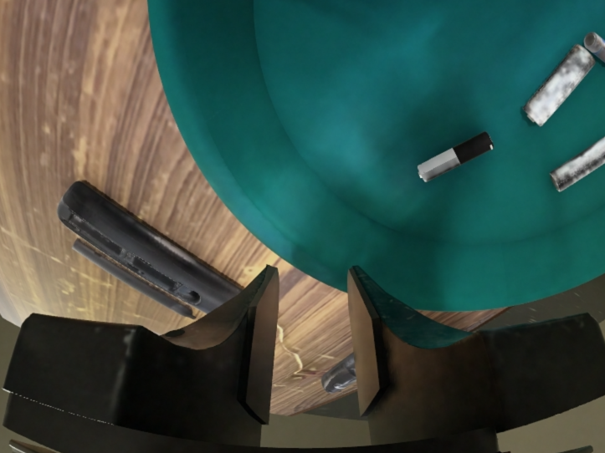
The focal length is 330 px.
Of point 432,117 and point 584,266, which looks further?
point 584,266

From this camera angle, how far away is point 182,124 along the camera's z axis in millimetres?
130

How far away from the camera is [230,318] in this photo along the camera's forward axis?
8.8cm

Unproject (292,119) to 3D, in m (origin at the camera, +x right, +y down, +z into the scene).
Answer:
(-0.005, -0.055, 0.165)

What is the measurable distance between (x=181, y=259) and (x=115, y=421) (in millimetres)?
231

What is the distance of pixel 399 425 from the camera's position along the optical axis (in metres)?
0.066

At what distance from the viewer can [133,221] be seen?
223 millimetres

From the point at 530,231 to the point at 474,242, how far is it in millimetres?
46

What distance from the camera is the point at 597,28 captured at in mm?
99

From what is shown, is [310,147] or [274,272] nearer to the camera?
[274,272]

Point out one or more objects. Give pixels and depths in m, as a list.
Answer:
- battery (567, 83): 0.114 m
- long remote back cover (158, 295): 0.301 m
- black remote (124, 237): 0.219 m

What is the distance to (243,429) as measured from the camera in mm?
81

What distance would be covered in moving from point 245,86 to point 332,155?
0.061 metres

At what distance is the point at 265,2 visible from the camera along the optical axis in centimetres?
12.3

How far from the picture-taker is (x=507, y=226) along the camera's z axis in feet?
0.656

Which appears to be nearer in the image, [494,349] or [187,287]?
[494,349]

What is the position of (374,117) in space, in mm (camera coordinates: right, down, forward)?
(36, -56, 160)

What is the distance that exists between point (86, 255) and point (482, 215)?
1.079 feet
